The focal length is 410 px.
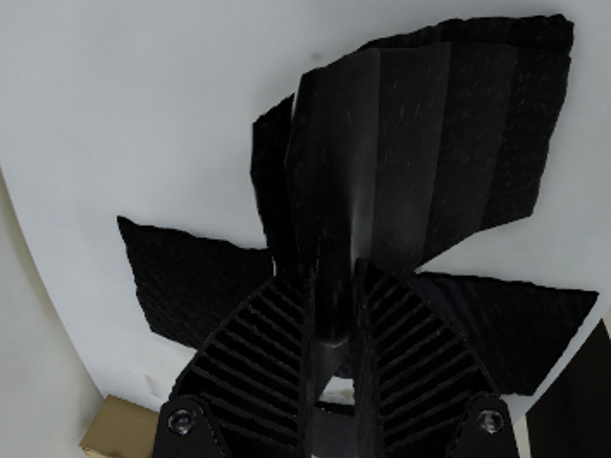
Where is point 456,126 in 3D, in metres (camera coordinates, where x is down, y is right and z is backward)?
(-0.048, 0.070, -0.176)

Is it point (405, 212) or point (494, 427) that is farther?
point (405, 212)

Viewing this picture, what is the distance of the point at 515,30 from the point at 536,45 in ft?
0.06

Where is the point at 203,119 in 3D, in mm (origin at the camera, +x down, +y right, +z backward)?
(-75, -71, -270)

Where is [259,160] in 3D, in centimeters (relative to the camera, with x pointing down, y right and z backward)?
(-1.5, -1.0, -8.6)

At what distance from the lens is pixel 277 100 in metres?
0.25

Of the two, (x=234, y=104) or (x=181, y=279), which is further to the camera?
(x=181, y=279)

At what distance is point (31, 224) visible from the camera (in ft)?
1.24

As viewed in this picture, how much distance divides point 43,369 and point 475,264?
529 mm

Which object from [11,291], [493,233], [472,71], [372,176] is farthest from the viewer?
[11,291]

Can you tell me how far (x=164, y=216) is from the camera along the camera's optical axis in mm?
328

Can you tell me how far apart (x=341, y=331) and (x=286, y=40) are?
0.19 metres

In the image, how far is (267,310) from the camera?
9.1cm

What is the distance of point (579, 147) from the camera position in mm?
223

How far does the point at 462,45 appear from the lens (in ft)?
0.49

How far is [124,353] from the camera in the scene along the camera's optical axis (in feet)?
1.58

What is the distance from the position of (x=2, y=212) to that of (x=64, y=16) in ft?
0.76

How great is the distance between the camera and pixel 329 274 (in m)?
0.10

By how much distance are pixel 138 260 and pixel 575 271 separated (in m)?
0.38

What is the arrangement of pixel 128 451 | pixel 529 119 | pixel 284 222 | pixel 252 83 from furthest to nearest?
pixel 128 451 → pixel 252 83 → pixel 529 119 → pixel 284 222

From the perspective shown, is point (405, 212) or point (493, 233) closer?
point (405, 212)

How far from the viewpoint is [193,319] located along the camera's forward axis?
39.5cm

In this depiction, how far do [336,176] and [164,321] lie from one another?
1.194 feet
